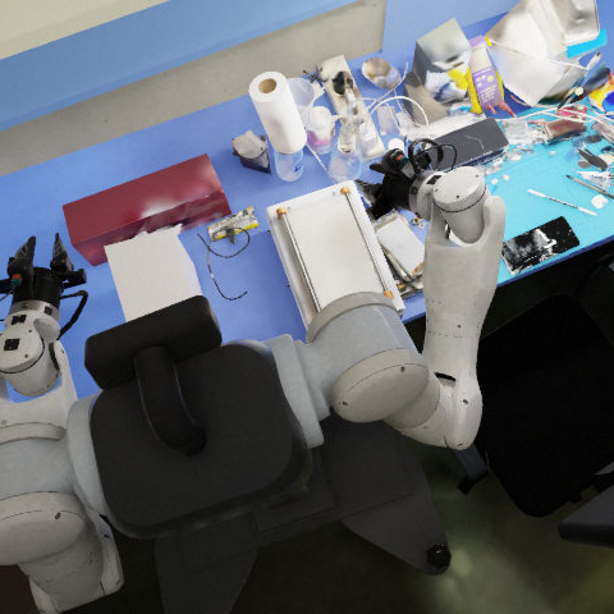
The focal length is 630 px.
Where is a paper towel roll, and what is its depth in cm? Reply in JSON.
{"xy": [282, 114], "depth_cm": 112.5}
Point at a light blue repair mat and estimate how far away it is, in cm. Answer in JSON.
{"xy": [550, 170], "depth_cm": 136.4}
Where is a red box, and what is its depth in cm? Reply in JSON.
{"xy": [150, 205], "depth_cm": 121.7}
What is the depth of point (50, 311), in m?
0.988
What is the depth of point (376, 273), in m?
1.179
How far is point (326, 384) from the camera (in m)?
0.684
